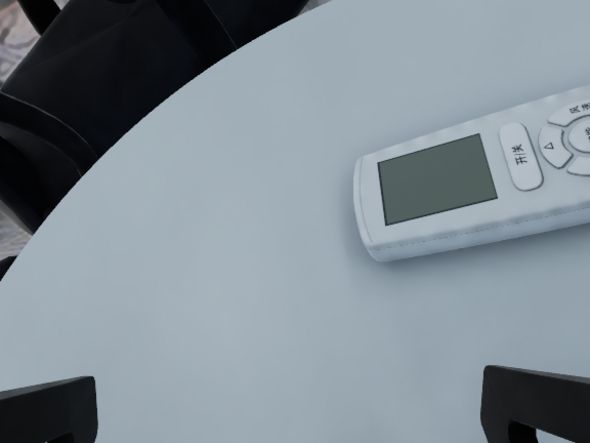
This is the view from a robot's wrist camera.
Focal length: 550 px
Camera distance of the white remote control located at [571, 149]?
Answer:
About 19.7 cm
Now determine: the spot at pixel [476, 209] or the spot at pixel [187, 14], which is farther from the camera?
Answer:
The spot at pixel [187, 14]
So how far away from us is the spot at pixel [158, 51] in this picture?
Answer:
About 78.3 cm
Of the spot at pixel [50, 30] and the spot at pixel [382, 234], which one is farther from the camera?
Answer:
The spot at pixel [50, 30]
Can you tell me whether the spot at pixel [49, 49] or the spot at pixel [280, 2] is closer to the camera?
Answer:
The spot at pixel [280, 2]
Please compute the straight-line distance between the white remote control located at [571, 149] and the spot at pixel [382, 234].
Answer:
About 7.2 cm
